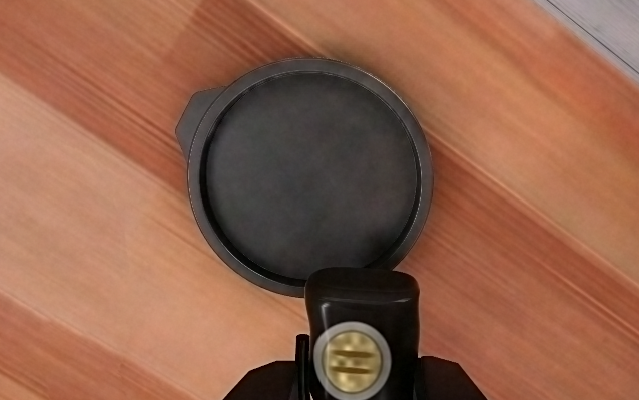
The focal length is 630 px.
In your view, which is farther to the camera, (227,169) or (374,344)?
(227,169)

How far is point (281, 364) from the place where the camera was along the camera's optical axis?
15.9cm

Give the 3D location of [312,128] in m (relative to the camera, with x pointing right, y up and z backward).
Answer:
(-0.002, 0.019, -0.172)

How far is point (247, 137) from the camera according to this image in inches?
6.84

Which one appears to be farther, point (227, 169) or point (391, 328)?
point (227, 169)

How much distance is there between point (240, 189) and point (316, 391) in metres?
0.059

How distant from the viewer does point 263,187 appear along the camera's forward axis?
0.177 meters

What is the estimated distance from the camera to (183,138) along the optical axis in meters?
0.171

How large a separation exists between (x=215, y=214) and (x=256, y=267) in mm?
19

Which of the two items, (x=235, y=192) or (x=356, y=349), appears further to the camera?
(x=235, y=192)

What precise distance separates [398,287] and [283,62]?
6.4 cm

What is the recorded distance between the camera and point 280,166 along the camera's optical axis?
0.573 feet

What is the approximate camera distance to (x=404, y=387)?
0.149 metres

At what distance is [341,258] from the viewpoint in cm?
18.0

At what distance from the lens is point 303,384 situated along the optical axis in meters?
0.159

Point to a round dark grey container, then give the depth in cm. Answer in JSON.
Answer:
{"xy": [257, 145], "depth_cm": 17.4}

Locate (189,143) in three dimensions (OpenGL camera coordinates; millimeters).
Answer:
(-35, 15, -172)

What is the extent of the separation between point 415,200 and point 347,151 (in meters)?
0.023
